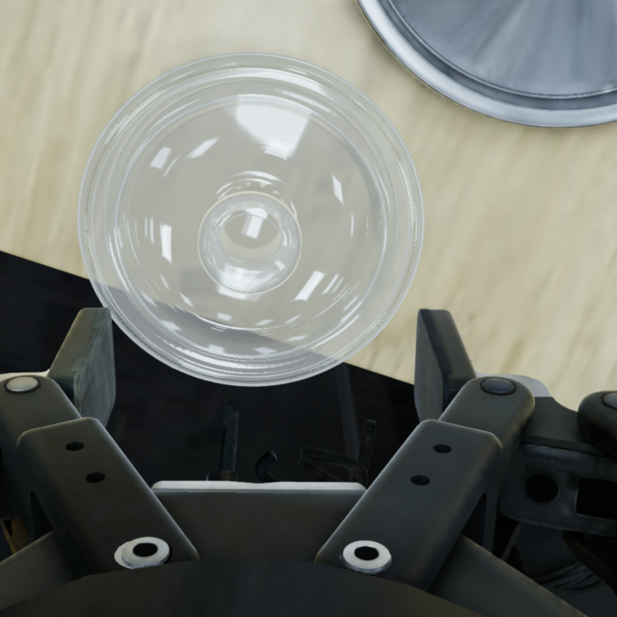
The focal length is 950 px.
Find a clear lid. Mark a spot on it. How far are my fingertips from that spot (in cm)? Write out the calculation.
Where the fingertips would meet: at (266, 343), depth ≈ 20.7 cm
Clear lid: at (243, 270), depth ≈ 23.4 cm
Ahead = object depth - fingertip depth = 23.4 - 20.7 = 2.7 cm
Right of the fingertips ≈ -0.6 cm
Down from the fingertips ≈ -1.7 cm
Distance = √(ahead² + right² + down²) = √(2.7² + (-0.6)² + (-1.7)²) = 3.2 cm
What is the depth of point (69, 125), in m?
0.250
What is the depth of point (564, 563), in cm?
119.5
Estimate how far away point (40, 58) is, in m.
0.244
